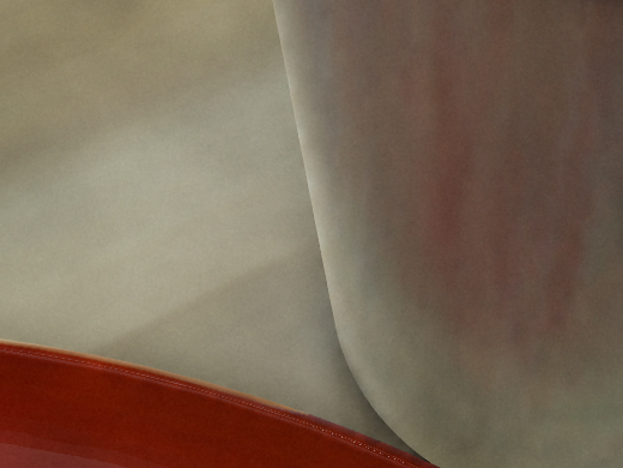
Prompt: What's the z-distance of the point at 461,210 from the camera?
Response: around 115 mm

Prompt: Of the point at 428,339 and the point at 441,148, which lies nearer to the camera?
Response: the point at 441,148

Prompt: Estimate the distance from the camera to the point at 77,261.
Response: around 178 mm

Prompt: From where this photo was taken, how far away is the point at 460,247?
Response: around 120 mm

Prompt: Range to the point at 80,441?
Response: around 142 mm

